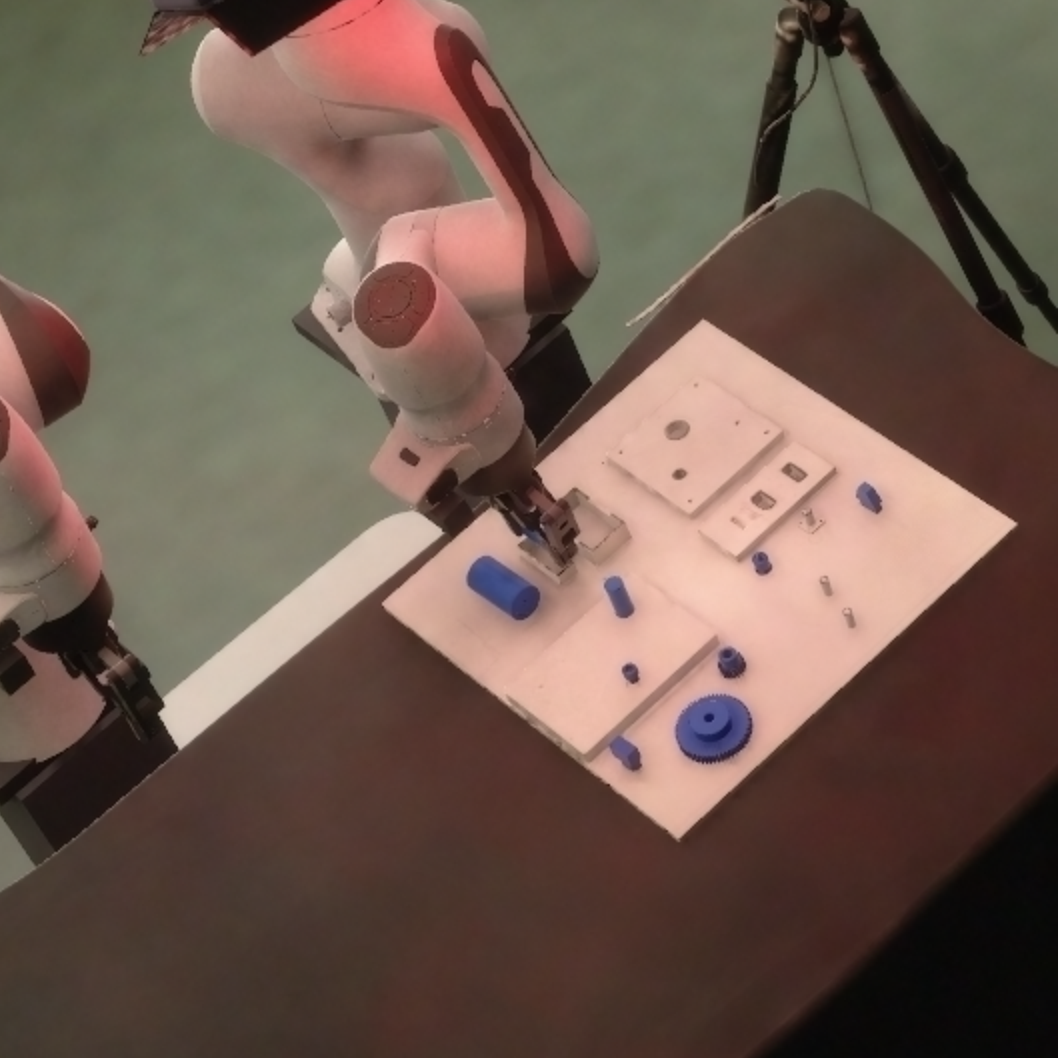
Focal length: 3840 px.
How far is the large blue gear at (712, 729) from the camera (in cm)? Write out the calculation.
Real span: about 6.3 cm
Endpoints: (680, 749), (747, 708)
Span in the image = sqrt((747 - 680)^2 + (749 - 708)^2) = 79 px
Depth = focal length * real span / span in the image = 3840 * 6.3 / 79 = 306.2 cm
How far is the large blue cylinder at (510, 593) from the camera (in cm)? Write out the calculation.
Real span: about 6.5 cm
Endpoints: (471, 566), (534, 609)
Span in the image = sqrt((534 - 471)^2 + (609 - 566)^2) = 76 px
Depth = focal length * real span / span in the image = 3840 * 6.5 / 76 = 328.4 cm
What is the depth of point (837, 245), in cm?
338.4
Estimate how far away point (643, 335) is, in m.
3.40
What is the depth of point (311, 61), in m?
2.90
